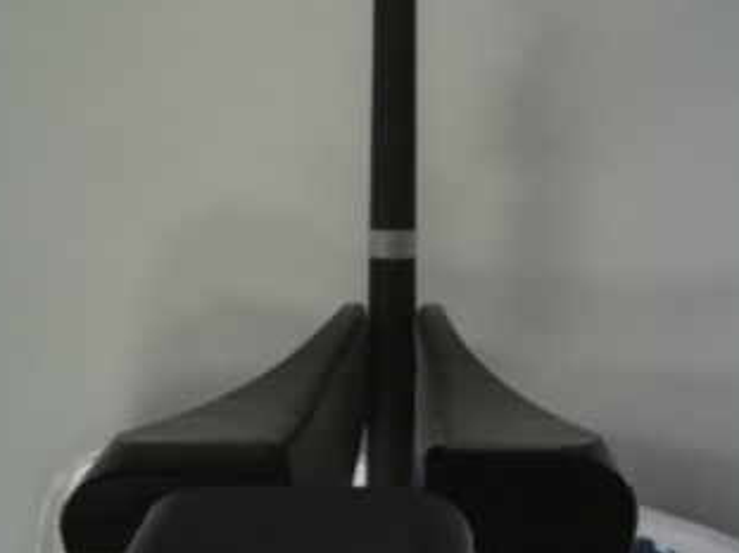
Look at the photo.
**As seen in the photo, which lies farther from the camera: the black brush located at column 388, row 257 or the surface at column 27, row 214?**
surface at column 27, row 214

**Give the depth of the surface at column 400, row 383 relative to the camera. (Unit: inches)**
4.6

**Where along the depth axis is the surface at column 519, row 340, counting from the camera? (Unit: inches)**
6.4

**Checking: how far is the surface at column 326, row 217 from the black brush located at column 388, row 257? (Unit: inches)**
2.7

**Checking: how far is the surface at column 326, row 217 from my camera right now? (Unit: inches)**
6.9

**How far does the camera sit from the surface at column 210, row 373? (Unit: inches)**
7.6

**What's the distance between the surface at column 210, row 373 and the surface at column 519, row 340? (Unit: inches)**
4.0

